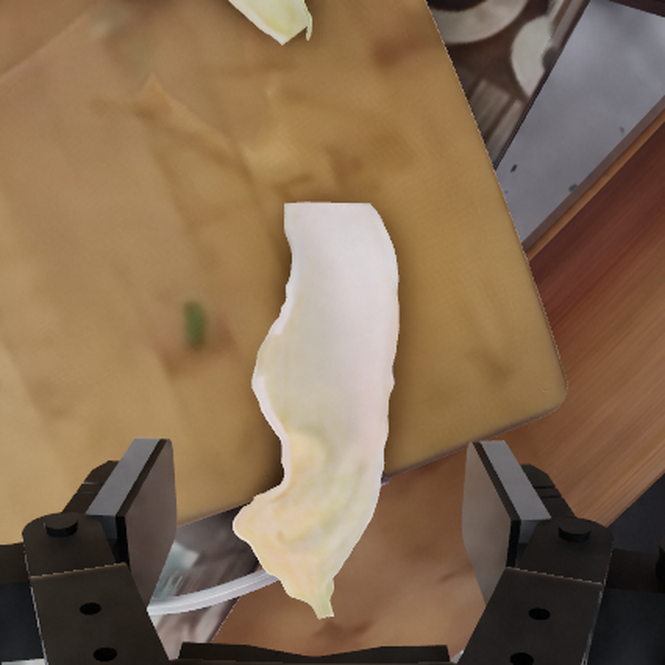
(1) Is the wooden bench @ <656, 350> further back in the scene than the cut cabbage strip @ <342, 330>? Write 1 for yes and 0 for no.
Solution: 1
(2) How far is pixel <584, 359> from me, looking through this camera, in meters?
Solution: 0.532 m
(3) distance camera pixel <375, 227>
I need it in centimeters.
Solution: 21.0 cm
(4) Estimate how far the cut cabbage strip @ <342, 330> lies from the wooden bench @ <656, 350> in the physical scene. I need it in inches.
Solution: 15.5 in
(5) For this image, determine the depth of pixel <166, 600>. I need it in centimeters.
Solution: 24.8 cm
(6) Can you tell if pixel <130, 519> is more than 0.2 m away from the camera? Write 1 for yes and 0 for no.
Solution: 0
